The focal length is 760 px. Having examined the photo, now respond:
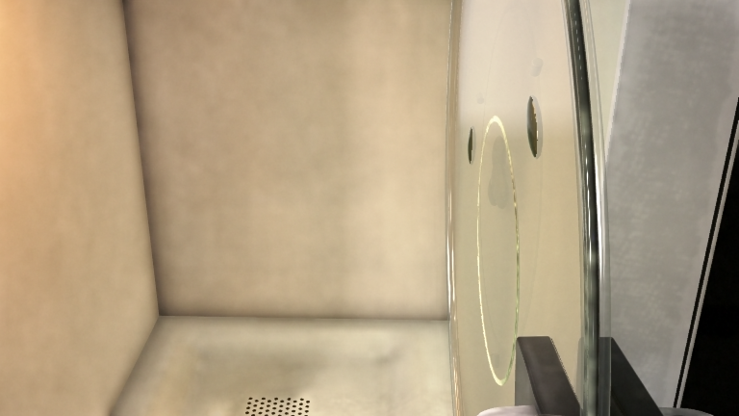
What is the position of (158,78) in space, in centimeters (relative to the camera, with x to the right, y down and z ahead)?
(-12.5, -7.7, 45.2)

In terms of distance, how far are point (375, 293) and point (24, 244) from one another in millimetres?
246

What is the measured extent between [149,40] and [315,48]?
96mm

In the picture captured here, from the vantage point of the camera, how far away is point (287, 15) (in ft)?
1.43

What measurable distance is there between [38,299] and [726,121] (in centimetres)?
28.2

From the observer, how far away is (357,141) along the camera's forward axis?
46.6 centimetres

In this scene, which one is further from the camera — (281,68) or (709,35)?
(281,68)

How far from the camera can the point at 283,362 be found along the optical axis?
0.49 meters

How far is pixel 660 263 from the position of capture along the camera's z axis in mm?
185

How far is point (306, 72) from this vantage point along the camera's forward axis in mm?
449

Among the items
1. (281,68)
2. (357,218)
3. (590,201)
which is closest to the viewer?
(590,201)

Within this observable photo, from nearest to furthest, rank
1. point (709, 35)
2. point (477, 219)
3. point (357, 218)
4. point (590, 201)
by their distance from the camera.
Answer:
point (590, 201) < point (709, 35) < point (477, 219) < point (357, 218)

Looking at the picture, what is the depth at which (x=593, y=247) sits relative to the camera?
120 millimetres

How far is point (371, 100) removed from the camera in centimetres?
45.6

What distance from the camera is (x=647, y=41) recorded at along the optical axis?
0.535 ft

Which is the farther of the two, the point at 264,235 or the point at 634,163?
the point at 264,235

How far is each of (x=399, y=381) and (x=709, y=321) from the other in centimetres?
25.5

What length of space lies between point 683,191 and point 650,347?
4.3 cm

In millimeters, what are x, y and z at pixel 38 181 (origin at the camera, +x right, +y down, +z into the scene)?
(-143, -11, 330)

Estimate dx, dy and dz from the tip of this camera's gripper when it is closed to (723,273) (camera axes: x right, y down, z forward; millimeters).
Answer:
(64, -17, 64)

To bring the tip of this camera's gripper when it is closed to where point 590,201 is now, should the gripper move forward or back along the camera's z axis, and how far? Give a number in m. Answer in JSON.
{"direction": "back", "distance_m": 0.042}

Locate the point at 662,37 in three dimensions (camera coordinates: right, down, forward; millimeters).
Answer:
(63, -36, 163)

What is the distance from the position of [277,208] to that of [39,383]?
19.0cm

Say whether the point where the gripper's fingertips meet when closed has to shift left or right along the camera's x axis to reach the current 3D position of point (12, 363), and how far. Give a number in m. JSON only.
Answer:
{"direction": "left", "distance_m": 0.185}

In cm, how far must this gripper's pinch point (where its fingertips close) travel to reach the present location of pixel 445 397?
28.8

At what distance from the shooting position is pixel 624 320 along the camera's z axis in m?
0.19

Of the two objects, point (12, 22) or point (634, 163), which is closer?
point (634, 163)
